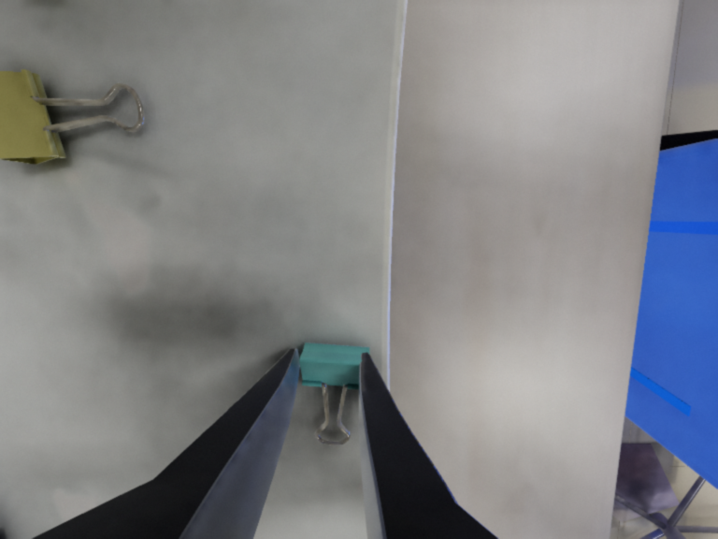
Q: Estimate depth: the teal binder clip at (321, 356). [cm] Return JSON.
A: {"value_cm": 10.0}
Q: Estimate depth: point (455, 288). [cm] Return JSON.
A: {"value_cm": 16.6}
Q: Estimate depth: point (39, 58). [cm] Return JSON.
A: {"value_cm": 9.1}
Q: Estimate depth: point (280, 62). [cm] Return JSON.
A: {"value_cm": 8.9}
Q: Estimate depth: point (448, 72). [cm] Return JSON.
A: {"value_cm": 14.2}
Q: Estimate depth: point (457, 79). [cm] Return JSON.
A: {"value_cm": 14.2}
Q: From the camera, how far is point (509, 226), in cm? Return JSON.
A: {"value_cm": 15.7}
